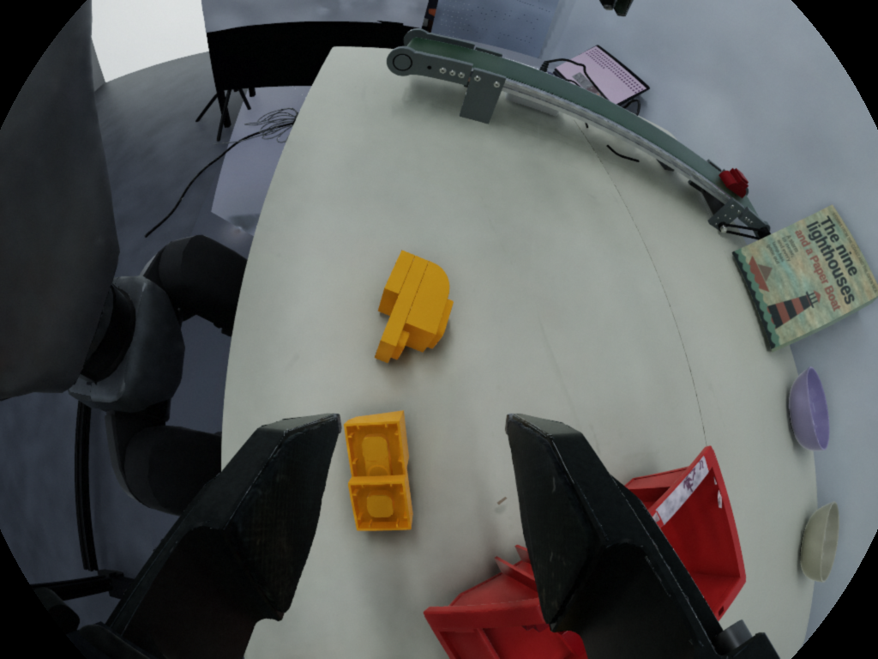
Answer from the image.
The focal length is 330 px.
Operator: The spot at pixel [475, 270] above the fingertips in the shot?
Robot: Yes.
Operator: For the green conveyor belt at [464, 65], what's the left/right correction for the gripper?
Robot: 32 mm right.
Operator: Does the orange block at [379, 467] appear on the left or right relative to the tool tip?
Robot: Left.
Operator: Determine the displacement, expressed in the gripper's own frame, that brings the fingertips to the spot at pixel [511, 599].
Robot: 40 mm right, 114 mm down, 6 mm forward.
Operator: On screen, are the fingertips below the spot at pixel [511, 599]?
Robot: No.
